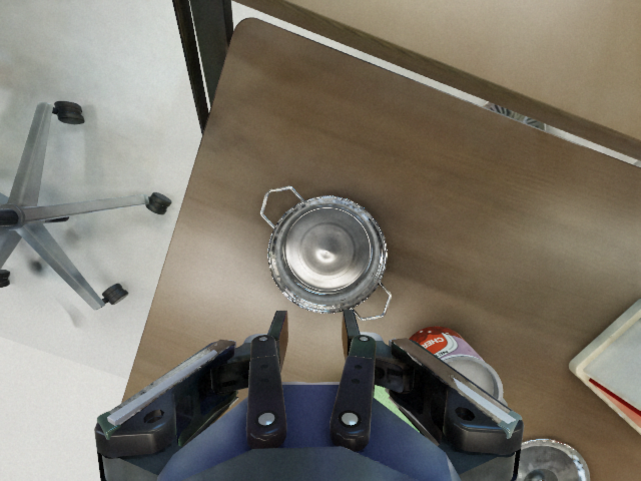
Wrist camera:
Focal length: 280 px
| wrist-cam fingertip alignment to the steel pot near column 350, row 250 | right 31 millimeters and up 33 millimeters |
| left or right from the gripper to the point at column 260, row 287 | left |
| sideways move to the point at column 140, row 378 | left 180 millimeters |
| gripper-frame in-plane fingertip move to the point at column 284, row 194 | left 29 millimeters and up 84 millimeters |
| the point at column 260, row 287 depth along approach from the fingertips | 87 millimeters |
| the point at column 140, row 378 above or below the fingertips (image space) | below |
